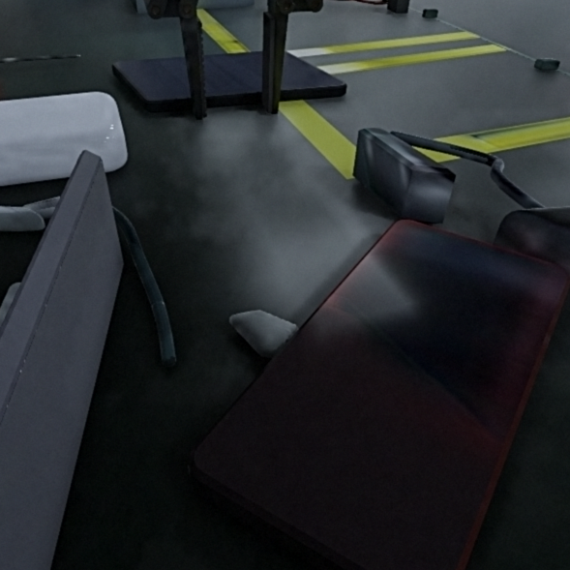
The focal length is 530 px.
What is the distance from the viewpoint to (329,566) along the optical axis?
14.0 centimetres

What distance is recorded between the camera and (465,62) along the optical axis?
49.8 cm

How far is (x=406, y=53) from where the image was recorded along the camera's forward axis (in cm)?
51.4

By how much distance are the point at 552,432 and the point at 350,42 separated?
46.0 cm

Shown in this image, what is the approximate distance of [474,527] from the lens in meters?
0.145

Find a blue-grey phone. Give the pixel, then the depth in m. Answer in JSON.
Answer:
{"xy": [165, 87], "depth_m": 0.404}

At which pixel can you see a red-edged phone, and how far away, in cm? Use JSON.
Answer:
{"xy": [344, 425], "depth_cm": 16.8}

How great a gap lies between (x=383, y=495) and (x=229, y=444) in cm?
4.8

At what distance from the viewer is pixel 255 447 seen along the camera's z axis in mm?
160

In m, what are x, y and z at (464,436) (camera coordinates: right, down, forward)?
(0.055, 0.048, 0.167)

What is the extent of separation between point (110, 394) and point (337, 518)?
0.094 m

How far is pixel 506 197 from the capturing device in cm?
31.0

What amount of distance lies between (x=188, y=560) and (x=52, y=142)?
24.1 centimetres

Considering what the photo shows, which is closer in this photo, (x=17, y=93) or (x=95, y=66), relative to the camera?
(x=17, y=93)

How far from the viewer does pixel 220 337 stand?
21.5cm

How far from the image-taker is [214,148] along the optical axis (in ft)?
1.142

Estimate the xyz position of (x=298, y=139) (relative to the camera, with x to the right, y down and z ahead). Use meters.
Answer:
(0.007, -0.097, 0.362)

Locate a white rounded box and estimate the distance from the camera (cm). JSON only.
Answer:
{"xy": [12, 150], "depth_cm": 28.8}
